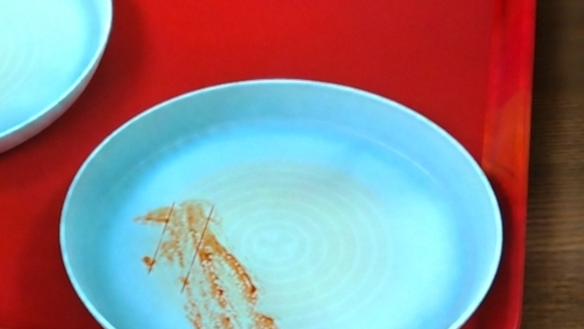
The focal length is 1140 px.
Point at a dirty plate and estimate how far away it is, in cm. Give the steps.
Position in the image: (211, 205)
Edge pixels: (60, 240), (502, 240)
Size in pixels = 502 - 60 = 442 px
Actual size ≈ 18.5 cm
Distance from the camera = focal length × actual size / size in pixels = 1140 × 18.5 / 442 = 47.7 cm
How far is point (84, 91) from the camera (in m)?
0.584
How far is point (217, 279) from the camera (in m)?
0.482
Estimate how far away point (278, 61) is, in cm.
58.0
